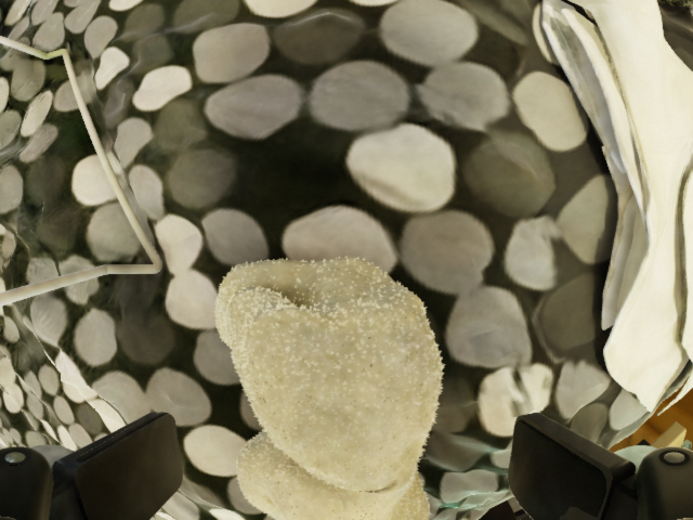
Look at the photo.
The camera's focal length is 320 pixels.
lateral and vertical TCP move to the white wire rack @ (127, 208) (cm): 14.2 left, 9.6 up
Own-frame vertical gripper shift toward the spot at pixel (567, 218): up
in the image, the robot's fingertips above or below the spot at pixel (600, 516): above
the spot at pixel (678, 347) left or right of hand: right
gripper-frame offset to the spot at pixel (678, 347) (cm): 28.1 right, 1.2 down, 8.5 forward
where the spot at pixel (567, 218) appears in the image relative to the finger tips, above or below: above
